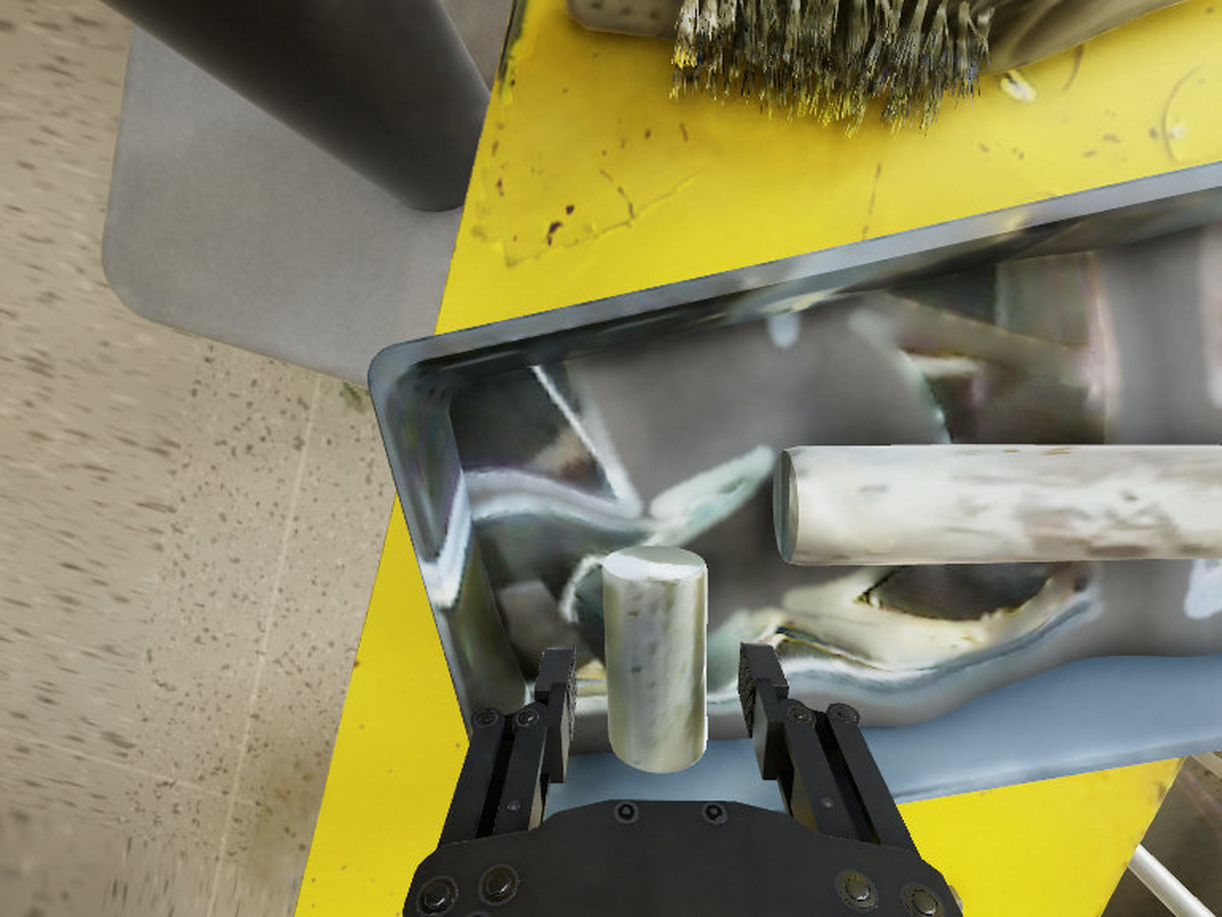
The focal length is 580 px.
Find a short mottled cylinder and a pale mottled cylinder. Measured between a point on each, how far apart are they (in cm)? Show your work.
Short mottled cylinder: pixel (637, 624), depth ≈ 15.3 cm
Pale mottled cylinder: pixel (980, 486), depth ≈ 14.5 cm
Difference in the image plane ≈ 9.3 cm
Depth difference = 15.3 − 14.5 = 0.8 cm
Total distance = √(difference in the image plane² + depth difference²) = √(9.3² + 0.8²) = 9.3 cm
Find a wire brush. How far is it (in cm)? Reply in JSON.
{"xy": [906, 40], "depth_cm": 18.2}
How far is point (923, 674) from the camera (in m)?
0.189
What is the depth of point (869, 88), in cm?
21.0
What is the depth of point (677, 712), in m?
0.158
